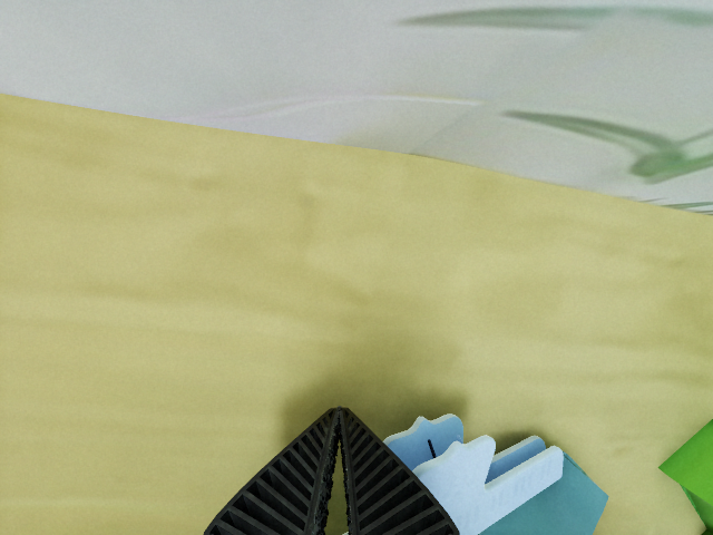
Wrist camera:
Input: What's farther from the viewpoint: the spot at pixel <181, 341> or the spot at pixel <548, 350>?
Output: the spot at pixel <548, 350>
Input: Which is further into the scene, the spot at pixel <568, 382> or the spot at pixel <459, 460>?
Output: the spot at pixel <568, 382>
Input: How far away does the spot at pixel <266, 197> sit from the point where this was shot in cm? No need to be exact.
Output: 13 centimetres
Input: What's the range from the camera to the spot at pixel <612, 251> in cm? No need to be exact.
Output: 17 centimetres
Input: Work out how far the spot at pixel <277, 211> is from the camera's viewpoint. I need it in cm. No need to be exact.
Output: 13 centimetres
